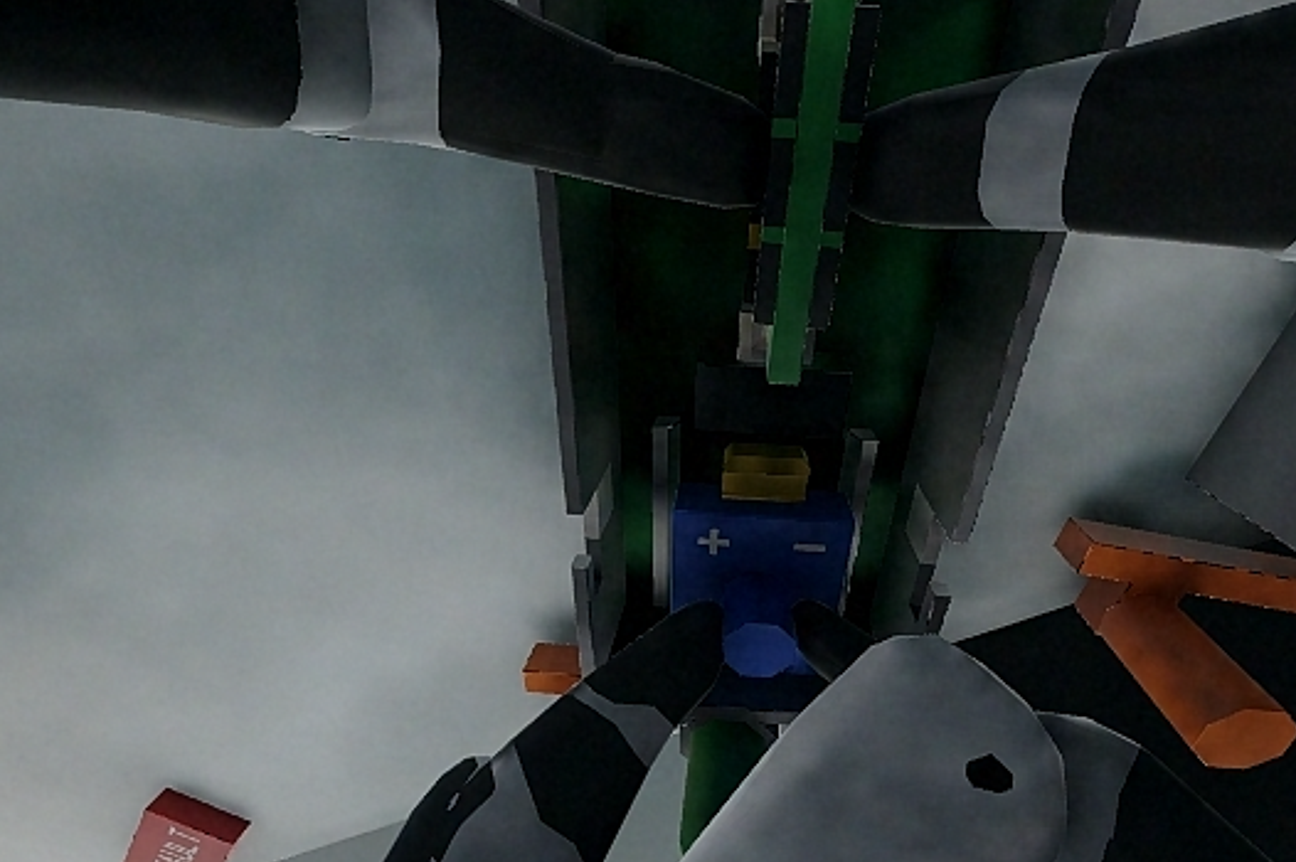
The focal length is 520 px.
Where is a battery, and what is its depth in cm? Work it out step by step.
Location: (772, 525)
Opposite edges: (755, 677), (769, 443)
Apparent size = √((769 − 755)² + (677 − 443)²) = 234 px
Physical size ≈ 4.2 cm
Distance = focal length × physical size / apparent size = 520 × 4.2 / 234 = 9.3 cm
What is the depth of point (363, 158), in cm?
9.7
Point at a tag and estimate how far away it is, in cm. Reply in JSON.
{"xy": [198, 843], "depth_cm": 19.5}
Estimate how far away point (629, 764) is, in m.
0.08
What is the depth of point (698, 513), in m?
0.10
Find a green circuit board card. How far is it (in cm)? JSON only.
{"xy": [787, 289], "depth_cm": 5.9}
